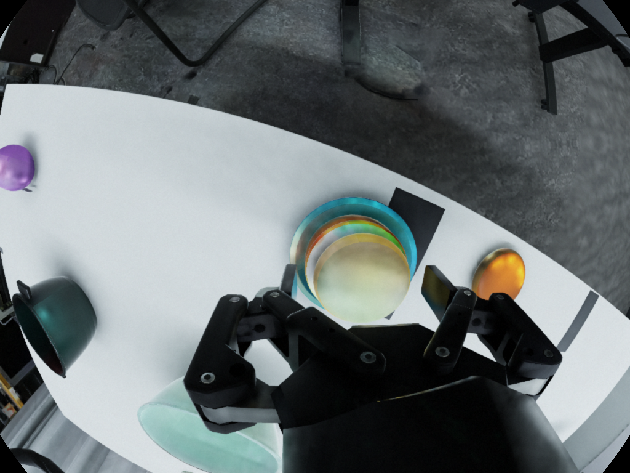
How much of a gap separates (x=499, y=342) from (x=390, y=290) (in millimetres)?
75

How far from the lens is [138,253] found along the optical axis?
0.207m

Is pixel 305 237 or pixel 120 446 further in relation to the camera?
pixel 120 446

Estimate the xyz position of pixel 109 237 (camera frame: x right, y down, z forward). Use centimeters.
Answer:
(-21.0, 0.1, 20.3)

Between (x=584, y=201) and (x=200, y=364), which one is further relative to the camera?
(x=584, y=201)

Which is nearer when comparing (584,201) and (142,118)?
(142,118)

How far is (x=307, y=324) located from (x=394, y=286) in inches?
3.15

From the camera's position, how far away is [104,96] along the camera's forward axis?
162 millimetres

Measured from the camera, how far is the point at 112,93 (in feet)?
0.531

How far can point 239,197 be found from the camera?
0.190 m

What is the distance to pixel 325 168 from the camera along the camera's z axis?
182 mm

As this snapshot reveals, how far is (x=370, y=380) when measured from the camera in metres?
0.069

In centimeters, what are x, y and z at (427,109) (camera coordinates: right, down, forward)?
(44.5, -49.8, 86.0)

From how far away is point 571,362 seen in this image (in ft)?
0.839

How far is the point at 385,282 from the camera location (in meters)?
0.150

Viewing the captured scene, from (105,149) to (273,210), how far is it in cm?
18.0

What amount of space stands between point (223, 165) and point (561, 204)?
1609 millimetres
